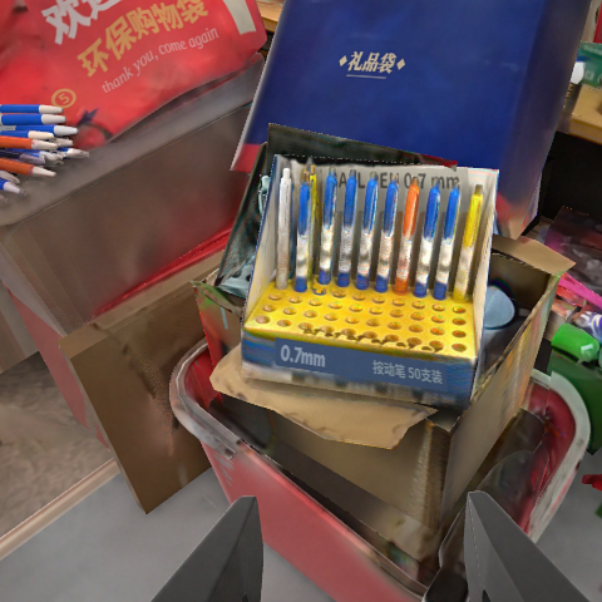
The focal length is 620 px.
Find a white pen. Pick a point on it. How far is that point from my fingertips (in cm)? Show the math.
Where the fingertips would meet: pixel (362, 521), depth ≈ 10.6 cm
White pen: pixel (284, 238), depth ≈ 48.3 cm
Ahead = object depth − fingertip depth = 48.3 − 10.6 = 37.7 cm
Right of the fingertips ≈ -5.2 cm
Down from the fingertips ≈ -8.6 cm
Total distance = √(ahead² + right² + down²) = √(37.7² + (-5.2)² + (-8.6)²) = 39.0 cm
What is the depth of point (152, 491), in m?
0.833
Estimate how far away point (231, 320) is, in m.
0.571
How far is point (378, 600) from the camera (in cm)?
61.7
